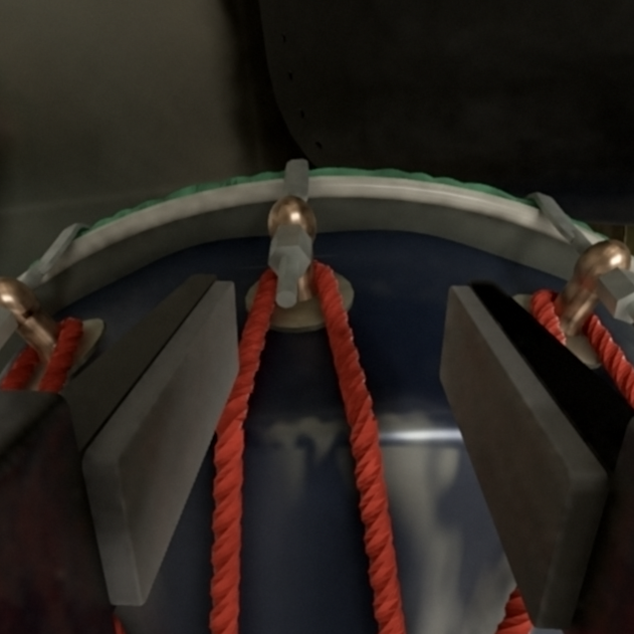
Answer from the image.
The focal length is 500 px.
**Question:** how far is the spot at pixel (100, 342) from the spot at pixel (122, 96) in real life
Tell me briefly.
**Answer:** The distance is about 37.0 cm.

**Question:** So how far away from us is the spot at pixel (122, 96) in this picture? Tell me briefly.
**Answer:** Roughly 44.4 cm from the viewpoint.

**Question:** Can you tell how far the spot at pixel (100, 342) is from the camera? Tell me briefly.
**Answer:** The depth is 15.4 cm.

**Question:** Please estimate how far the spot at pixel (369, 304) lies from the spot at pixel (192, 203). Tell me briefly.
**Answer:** Approximately 7.4 cm.

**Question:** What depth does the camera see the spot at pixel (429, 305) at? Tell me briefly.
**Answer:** That's 14.4 cm.

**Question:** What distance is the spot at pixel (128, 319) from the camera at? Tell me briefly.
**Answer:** Roughly 15.8 cm from the viewpoint.

